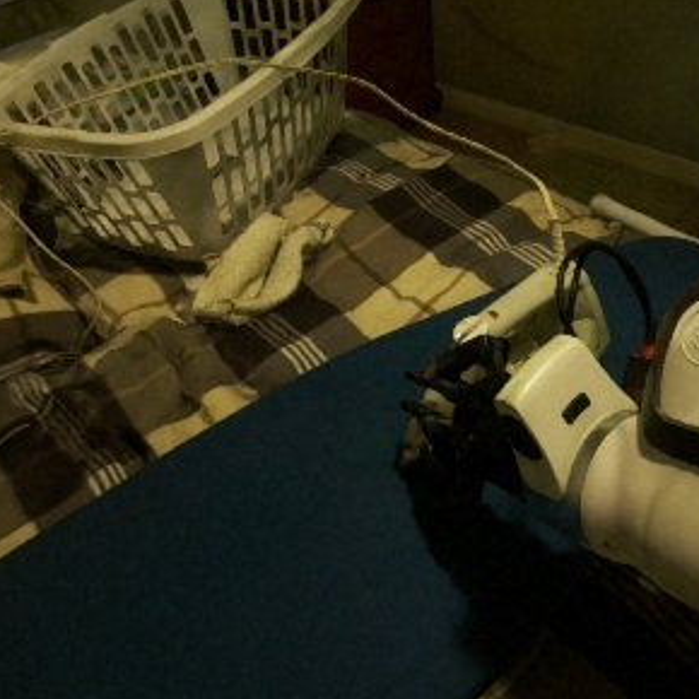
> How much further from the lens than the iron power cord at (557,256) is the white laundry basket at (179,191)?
about 23.5 cm
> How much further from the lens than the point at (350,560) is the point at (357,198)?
about 41.9 cm
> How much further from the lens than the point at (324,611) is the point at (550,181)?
about 156.4 cm
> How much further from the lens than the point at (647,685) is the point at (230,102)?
about 26.6 cm
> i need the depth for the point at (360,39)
about 205.4 cm
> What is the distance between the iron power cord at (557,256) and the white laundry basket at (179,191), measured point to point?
about 49.5 cm
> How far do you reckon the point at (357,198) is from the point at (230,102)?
about 27.2 cm
